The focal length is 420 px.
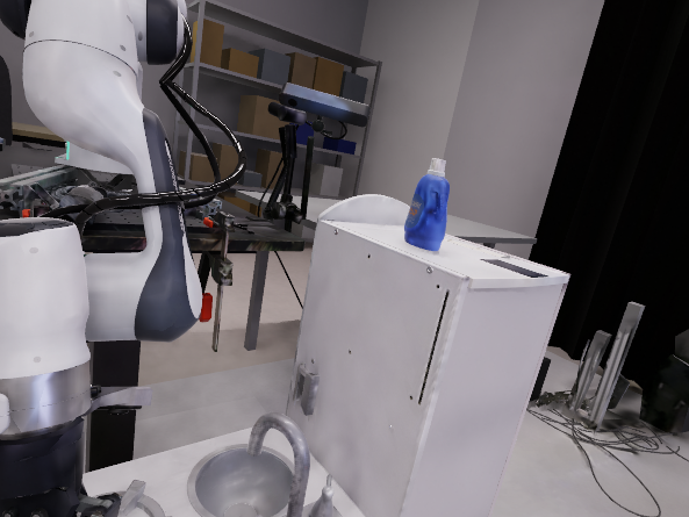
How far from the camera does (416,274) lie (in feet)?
1.73

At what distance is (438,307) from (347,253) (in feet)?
0.59

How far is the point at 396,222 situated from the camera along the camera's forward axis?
31.53 inches

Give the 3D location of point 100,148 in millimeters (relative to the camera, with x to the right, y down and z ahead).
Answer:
(-265, -120, 464)

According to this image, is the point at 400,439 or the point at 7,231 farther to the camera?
the point at 400,439

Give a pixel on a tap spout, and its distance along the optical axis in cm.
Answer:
[285, 429], 51.1 cm

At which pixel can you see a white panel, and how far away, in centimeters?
(388, 214), 78.2 centimeters

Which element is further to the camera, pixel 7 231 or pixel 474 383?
pixel 474 383

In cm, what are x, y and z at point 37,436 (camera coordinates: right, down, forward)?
(-26.1, 15.2, 36.2)

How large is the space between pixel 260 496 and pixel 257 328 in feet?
4.14

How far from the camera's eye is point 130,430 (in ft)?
2.79

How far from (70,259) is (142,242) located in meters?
0.31

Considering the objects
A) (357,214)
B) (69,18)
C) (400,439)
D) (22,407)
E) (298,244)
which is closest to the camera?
(22,407)

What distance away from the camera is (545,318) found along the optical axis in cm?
62.7

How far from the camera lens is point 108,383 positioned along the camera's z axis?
31.30 inches

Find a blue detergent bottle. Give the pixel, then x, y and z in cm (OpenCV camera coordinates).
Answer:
(429, 215), at (11.9, -6.0, 59.4)

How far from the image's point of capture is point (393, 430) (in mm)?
560

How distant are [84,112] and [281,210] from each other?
1.613ft

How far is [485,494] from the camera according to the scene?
691mm

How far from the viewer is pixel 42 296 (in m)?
0.35
